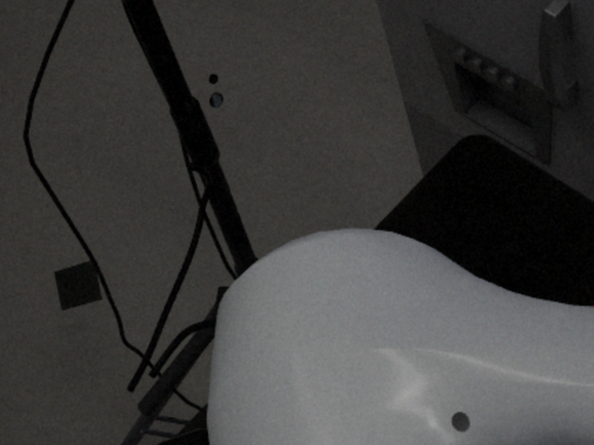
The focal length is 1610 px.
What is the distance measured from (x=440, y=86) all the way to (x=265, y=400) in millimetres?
954

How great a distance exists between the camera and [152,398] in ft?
4.91

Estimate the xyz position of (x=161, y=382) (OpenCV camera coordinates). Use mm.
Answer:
(-125, 147, 1486)

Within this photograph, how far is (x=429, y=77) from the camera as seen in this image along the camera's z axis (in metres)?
1.47

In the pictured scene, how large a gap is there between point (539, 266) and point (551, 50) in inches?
9.19

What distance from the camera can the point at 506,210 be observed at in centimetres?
106.7

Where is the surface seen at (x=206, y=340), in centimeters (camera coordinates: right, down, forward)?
(-8.2, 10.7, 145.5)

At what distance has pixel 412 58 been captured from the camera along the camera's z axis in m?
1.46

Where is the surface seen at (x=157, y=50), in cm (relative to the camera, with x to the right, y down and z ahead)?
(-9.3, -11.5, 108.0)

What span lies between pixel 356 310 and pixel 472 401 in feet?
0.18

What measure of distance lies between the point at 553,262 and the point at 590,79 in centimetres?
26.3

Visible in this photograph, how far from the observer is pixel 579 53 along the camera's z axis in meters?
1.24

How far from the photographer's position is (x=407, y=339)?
52.9cm

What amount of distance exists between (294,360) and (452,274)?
6.6 cm

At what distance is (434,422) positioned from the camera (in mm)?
516

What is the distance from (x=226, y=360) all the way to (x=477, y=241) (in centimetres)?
51.5

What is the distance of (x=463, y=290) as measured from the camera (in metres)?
0.55

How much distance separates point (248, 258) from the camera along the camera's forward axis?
131.3 cm
